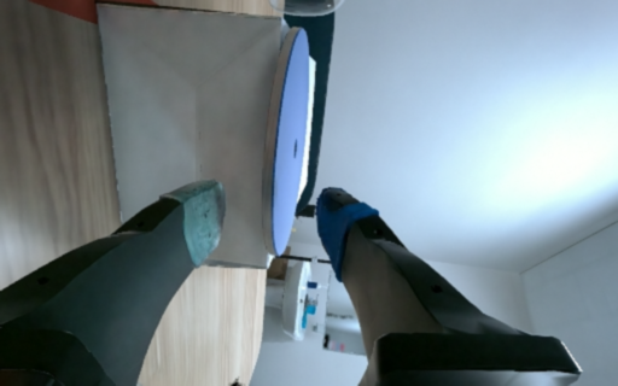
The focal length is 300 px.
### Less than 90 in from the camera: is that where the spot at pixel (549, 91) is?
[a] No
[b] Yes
b

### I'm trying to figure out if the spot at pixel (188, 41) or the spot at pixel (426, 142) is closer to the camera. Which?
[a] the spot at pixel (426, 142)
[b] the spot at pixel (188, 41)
b

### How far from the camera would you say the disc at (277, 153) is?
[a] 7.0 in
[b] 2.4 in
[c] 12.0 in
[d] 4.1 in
d

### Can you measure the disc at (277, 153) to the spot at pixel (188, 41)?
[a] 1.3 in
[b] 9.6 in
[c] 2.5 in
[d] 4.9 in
c

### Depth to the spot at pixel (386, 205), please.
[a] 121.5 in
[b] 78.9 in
b

